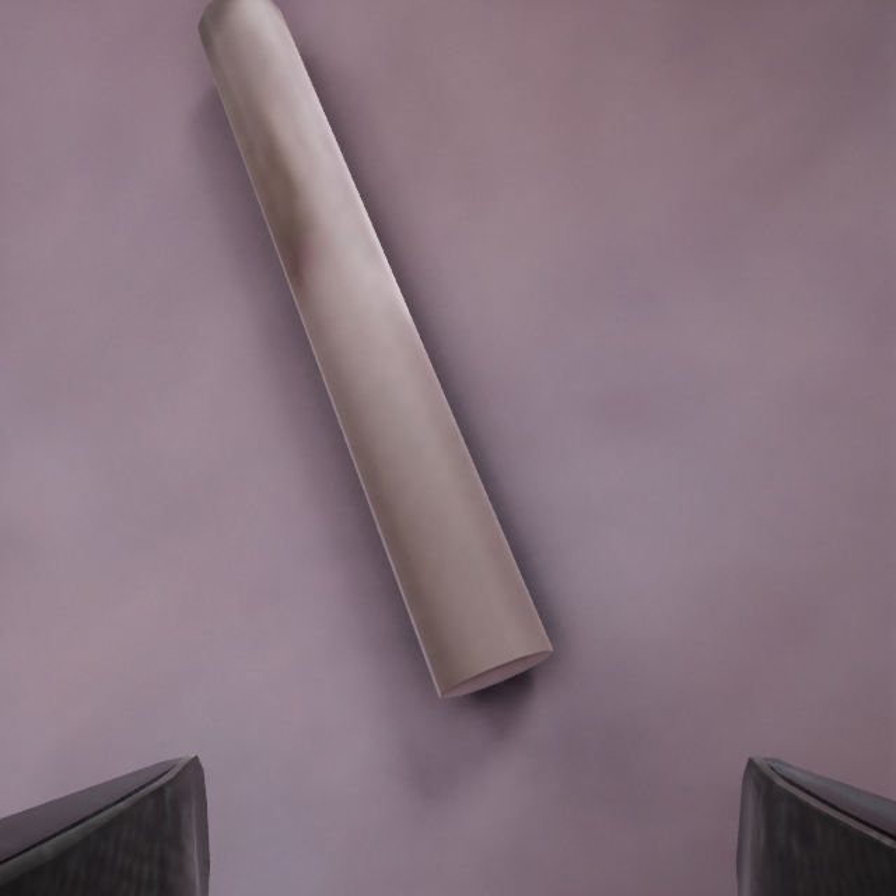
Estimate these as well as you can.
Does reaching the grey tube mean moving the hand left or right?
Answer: Left for the grey tube.
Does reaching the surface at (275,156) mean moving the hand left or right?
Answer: Left for the surface at (275,156).
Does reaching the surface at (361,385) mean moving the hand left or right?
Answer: Left for the surface at (361,385).
